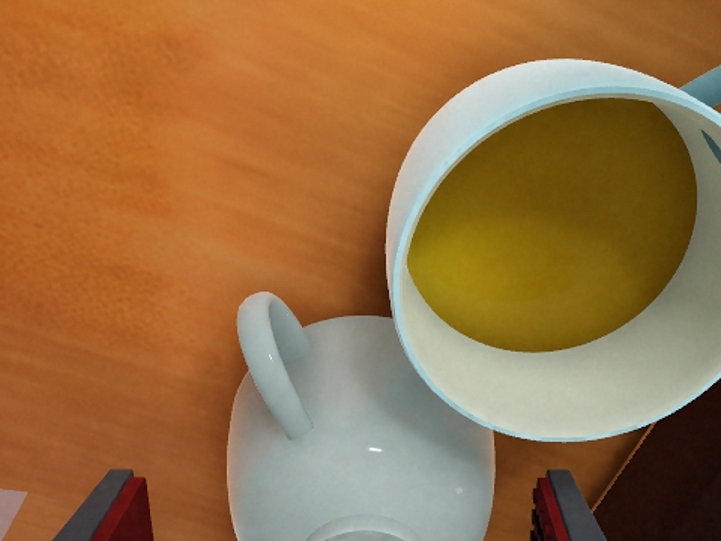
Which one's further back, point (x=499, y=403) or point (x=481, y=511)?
point (x=481, y=511)
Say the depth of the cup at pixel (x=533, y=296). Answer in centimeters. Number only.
14.1
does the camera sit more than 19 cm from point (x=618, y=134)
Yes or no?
no
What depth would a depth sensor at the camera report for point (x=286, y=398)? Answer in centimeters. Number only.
14.1
